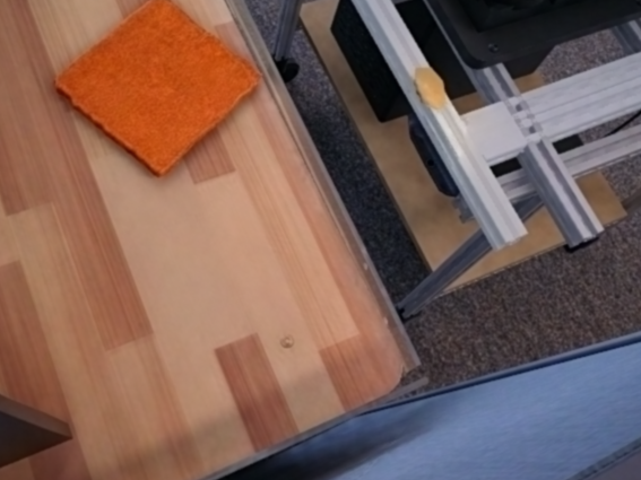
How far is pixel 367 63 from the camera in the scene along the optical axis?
0.912 metres

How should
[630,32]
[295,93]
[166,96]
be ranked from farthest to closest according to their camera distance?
[295,93] > [630,32] > [166,96]

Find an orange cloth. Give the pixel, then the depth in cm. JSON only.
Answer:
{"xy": [189, 77], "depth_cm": 50.1}

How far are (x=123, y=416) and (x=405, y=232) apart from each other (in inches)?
28.52

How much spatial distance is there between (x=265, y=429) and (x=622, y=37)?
0.441 metres

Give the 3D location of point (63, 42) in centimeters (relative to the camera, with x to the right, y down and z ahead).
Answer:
(-18.2, -14.0, 50.1)

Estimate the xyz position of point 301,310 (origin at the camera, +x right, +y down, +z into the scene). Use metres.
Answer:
(-0.012, 0.045, 0.466)

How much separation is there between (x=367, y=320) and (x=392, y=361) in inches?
1.20

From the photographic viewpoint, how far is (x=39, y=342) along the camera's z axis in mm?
427

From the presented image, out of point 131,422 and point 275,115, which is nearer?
point 131,422

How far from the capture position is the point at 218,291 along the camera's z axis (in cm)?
45.9

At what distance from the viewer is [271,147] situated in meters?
0.503

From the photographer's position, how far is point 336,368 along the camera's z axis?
457 mm

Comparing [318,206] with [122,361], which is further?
[318,206]

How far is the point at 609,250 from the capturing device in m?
1.152

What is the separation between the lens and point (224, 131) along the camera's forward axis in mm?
500

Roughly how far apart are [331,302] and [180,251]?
0.338 feet

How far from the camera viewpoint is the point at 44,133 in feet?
1.557
